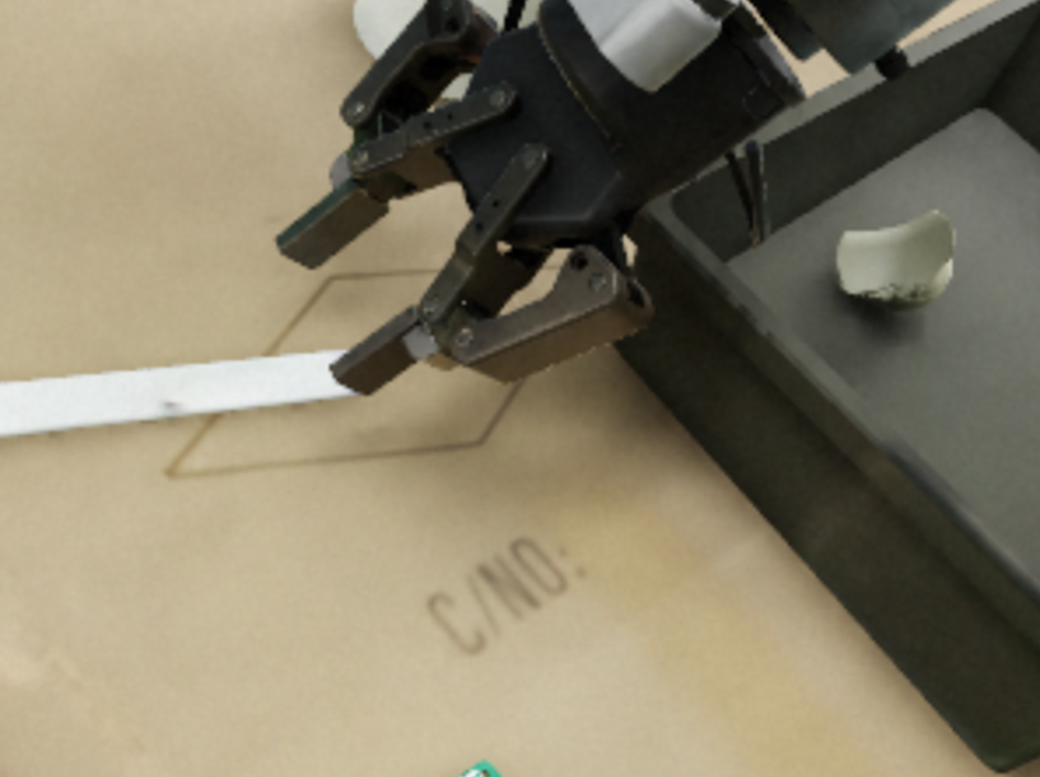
required jaw opening for the off-white curved scrap at (919,264) ... 3.8 cm
depth reading for the off-white curved scrap at (919,264) ... 70.2 cm
the off-white curved scrap at (919,264) span ... 5.3 cm
